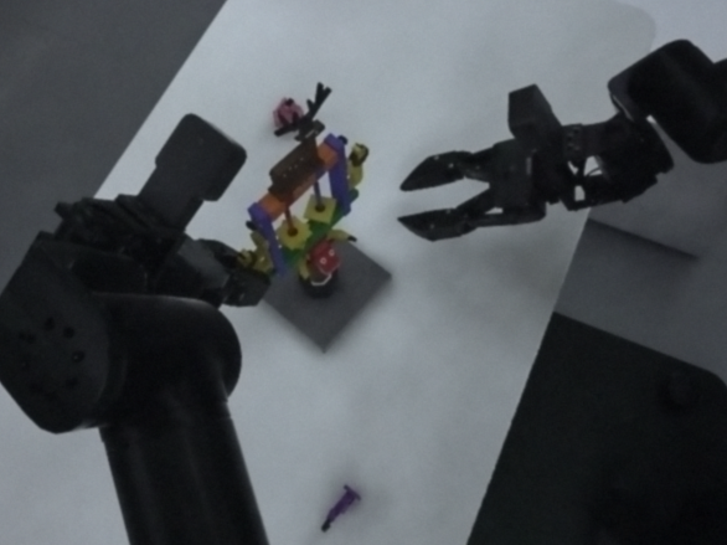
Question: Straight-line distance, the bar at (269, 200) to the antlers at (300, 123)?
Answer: 0.08 m

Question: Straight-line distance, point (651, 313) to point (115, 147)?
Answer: 1.41 m

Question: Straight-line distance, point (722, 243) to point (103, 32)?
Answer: 1.75 m

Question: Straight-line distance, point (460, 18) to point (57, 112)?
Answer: 1.34 m

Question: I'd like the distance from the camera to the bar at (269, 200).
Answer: 0.66 m

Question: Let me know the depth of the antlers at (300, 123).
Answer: 0.61 m

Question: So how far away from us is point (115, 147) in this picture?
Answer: 1.94 m

